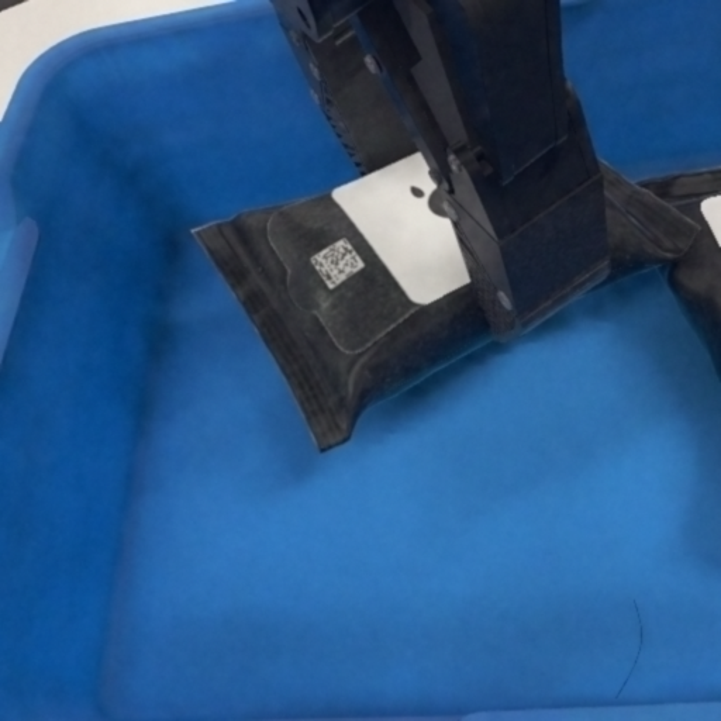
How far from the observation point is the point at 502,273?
15.8 cm

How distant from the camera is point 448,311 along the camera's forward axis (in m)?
0.199

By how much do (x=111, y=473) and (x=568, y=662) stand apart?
0.143 metres

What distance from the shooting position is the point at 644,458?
215mm

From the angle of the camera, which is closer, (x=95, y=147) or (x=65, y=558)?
(x=65, y=558)

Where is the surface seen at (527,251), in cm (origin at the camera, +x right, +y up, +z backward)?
(3.5, 2.3, -15.3)

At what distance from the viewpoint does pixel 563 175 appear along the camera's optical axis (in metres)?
0.144

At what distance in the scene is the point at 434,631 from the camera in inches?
7.75

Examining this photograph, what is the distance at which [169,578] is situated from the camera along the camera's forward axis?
0.218m

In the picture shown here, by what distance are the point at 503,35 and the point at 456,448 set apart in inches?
5.45

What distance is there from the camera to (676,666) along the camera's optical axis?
0.183 meters

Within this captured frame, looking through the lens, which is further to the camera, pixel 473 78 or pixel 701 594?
pixel 701 594

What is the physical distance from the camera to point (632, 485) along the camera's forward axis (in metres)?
0.211

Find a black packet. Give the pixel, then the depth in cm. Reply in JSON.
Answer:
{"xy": [337, 317], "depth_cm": 20.2}

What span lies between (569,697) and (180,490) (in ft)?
0.421

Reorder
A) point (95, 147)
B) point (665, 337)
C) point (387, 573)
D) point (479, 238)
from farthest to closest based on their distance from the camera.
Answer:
point (95, 147) > point (665, 337) > point (387, 573) > point (479, 238)

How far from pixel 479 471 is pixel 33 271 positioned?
145 mm

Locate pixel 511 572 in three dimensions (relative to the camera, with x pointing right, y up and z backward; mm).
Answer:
(42, -59, -202)
